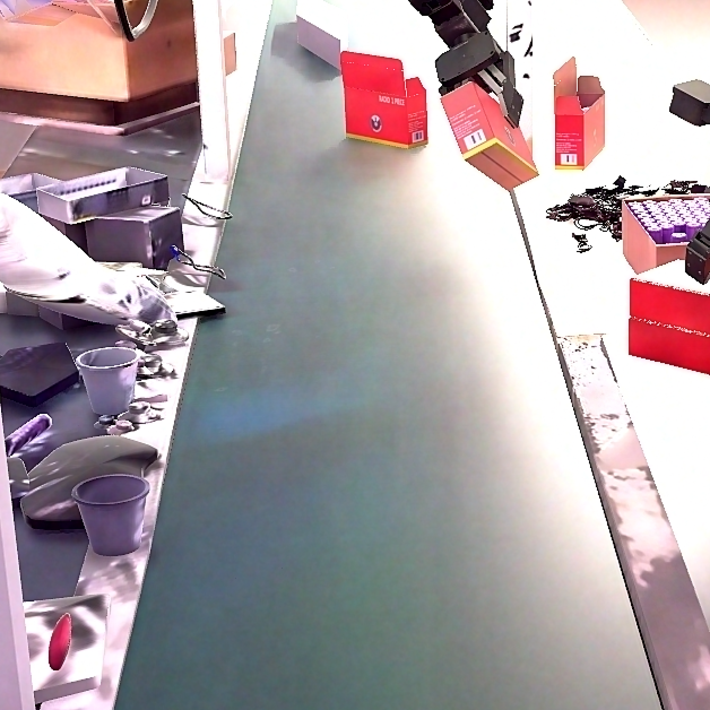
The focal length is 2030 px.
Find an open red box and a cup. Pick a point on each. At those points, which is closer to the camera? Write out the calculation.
Open red box: at (578, 150), depth ≈ 295.2 cm
Cup: at (115, 383), depth ≈ 208.8 cm
Compare the depths: 208.8 < 295.2
Closer to the camera: cup
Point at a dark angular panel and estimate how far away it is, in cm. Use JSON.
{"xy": [18, 375], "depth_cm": 220.3}
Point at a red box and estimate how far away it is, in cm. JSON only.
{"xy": [490, 140], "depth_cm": 231.3}
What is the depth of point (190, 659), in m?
1.590
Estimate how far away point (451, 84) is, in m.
2.466
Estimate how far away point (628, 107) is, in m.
3.339
